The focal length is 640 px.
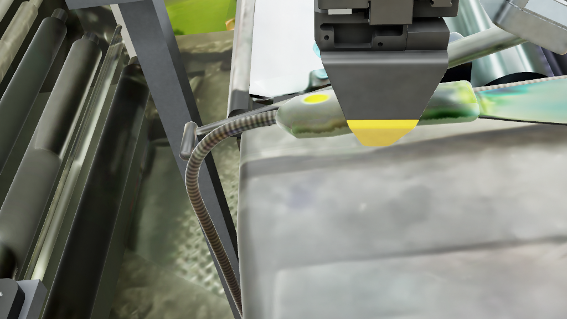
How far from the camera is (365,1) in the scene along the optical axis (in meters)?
0.28

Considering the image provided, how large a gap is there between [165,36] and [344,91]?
51.9cm

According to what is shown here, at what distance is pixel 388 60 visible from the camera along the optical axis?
0.30 m

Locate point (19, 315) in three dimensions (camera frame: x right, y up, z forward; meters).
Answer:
(-0.154, -0.091, 0.373)

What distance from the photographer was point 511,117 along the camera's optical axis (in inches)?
13.40

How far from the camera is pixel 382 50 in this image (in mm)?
305

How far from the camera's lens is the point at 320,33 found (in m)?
0.30

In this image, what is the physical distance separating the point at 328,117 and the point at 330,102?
10mm

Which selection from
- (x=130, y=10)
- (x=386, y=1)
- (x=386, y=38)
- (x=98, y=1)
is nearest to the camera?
(x=386, y=1)

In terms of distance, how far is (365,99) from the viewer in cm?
31.2

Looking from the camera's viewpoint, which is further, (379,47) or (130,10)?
(130,10)

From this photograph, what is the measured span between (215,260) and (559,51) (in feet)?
2.81

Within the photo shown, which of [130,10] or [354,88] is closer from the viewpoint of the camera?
[354,88]

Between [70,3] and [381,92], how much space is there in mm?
454

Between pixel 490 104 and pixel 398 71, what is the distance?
0.266 ft

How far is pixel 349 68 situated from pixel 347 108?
22 mm

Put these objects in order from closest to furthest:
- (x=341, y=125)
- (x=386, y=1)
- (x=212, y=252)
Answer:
(x=386, y=1), (x=341, y=125), (x=212, y=252)

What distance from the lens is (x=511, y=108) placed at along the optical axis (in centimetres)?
34.8

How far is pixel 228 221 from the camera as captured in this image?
1.05m

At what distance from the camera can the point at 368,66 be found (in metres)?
0.30

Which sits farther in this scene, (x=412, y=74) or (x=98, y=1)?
(x=98, y=1)

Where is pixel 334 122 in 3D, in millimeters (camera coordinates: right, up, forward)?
(28, 20, 350)

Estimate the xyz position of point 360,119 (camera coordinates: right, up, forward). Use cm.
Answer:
(3.8, 2.0, 31.9)
